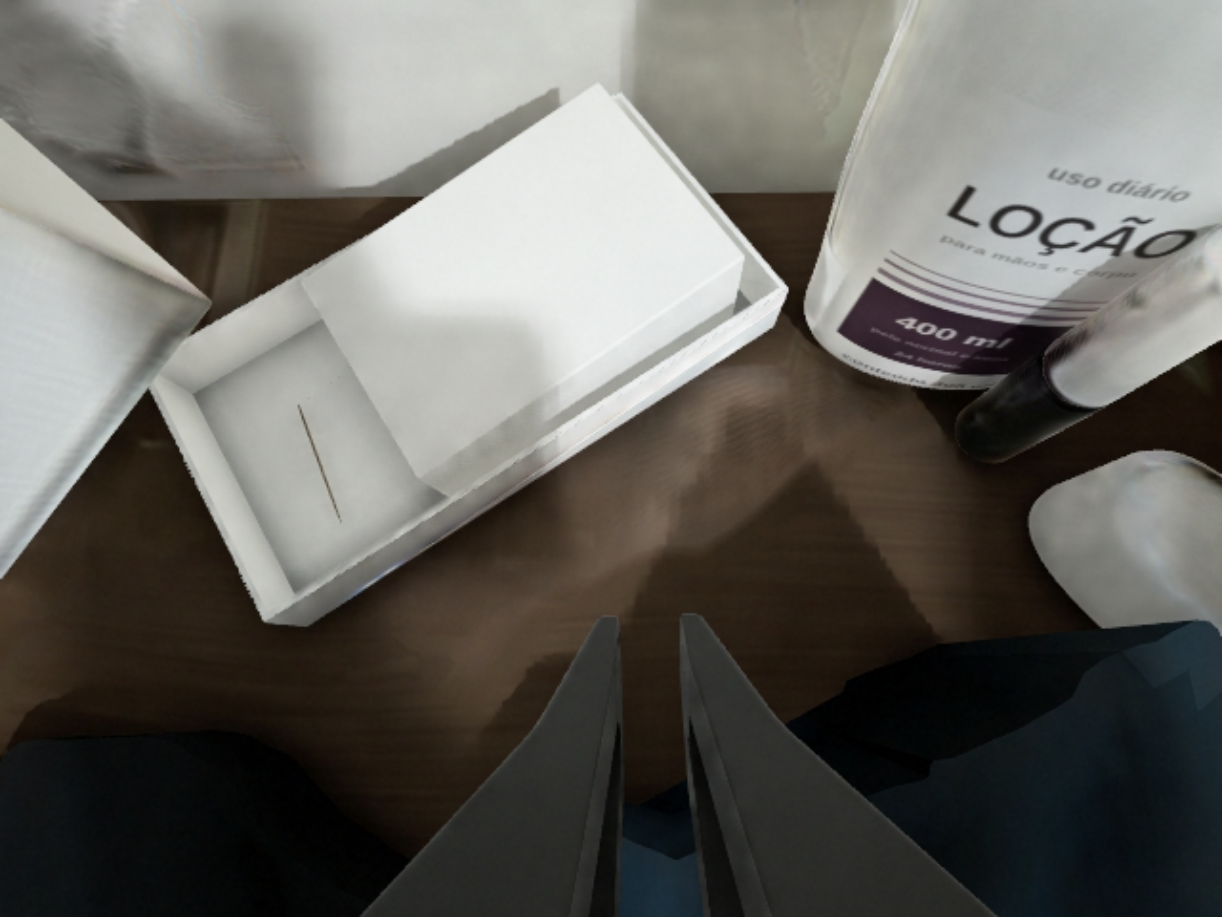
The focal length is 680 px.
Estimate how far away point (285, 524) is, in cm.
20.5
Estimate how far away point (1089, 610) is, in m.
0.18
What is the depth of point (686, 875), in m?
0.14
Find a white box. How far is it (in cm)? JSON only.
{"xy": [424, 394], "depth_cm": 18.2}
